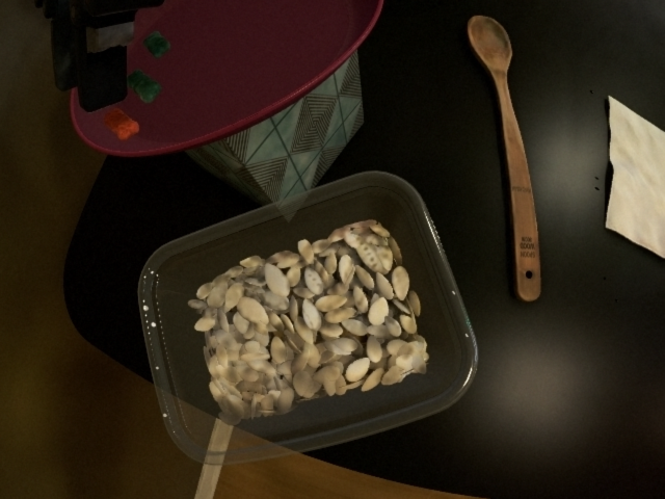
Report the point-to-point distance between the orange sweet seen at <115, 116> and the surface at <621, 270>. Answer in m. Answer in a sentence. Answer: The straight-line distance between the orange sweet seen at <115, 116> and the surface at <621, 270> is 0.384 m.
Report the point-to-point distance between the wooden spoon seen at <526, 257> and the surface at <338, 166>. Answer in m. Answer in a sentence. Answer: The straight-line distance between the wooden spoon seen at <526, 257> and the surface at <338, 166> is 0.166 m.
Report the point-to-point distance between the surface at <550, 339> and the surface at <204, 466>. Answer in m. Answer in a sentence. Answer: The straight-line distance between the surface at <550, 339> and the surface at <204, 466> is 0.956 m.
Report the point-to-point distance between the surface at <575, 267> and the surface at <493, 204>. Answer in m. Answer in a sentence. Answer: The straight-line distance between the surface at <575, 267> and the surface at <493, 204> is 0.089 m.
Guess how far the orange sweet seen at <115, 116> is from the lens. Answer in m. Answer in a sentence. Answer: The depth at the orange sweet seen at <115, 116> is 0.140 m.
